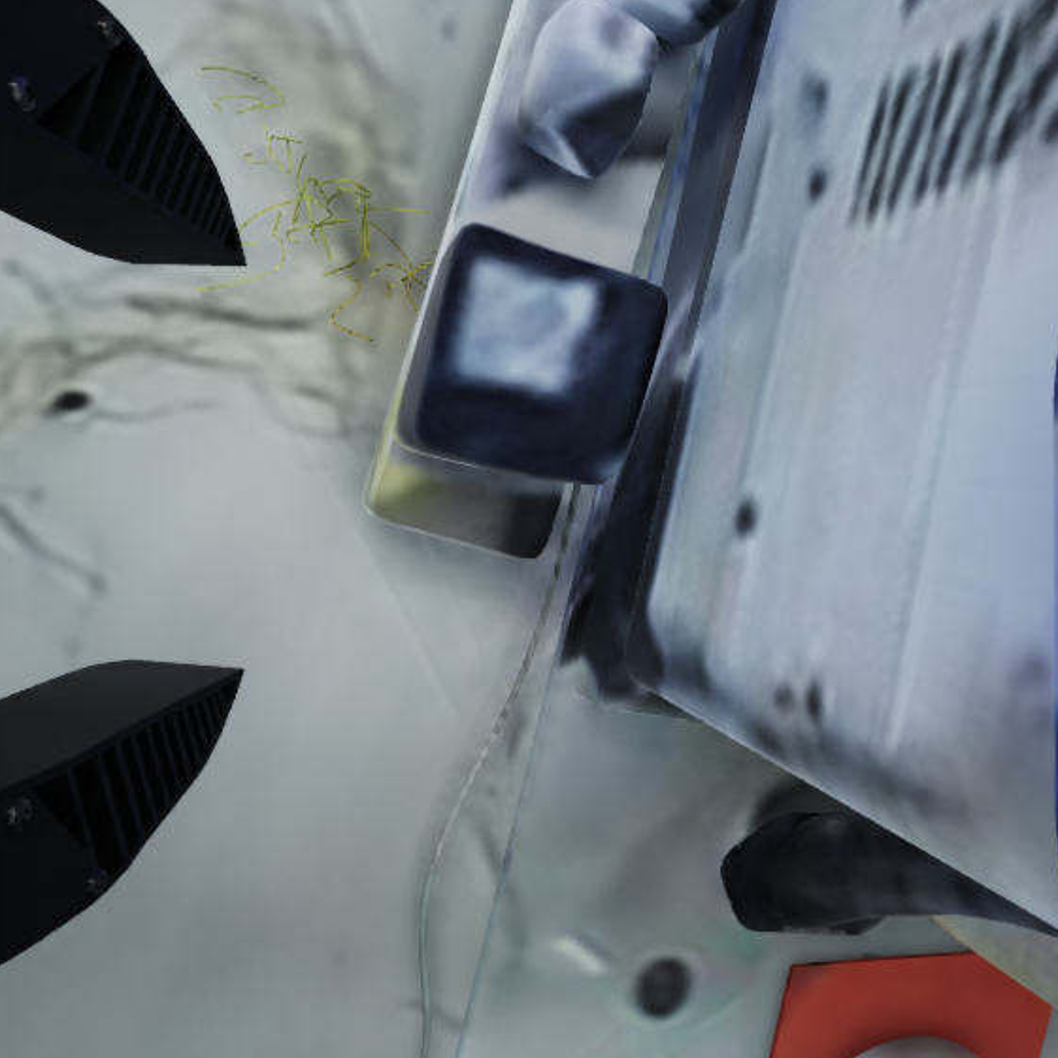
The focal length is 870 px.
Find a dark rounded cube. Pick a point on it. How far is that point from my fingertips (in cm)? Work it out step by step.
Where the fingertips would meet: at (214, 466), depth ≈ 17.8 cm
Dark rounded cube: at (527, 325), depth ≈ 22.3 cm
Ahead = object depth - fingertip depth = 22.3 - 17.8 = 4.5 cm
Right of the fingertips ≈ 6.0 cm
Down from the fingertips ≈ -3.8 cm
Distance = √(ahead² + right² + down²) = √(4.5² + 6.0² + (-3.8)²) = 8.4 cm
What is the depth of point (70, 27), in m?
0.12
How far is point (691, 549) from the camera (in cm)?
25.7
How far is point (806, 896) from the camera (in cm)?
31.5
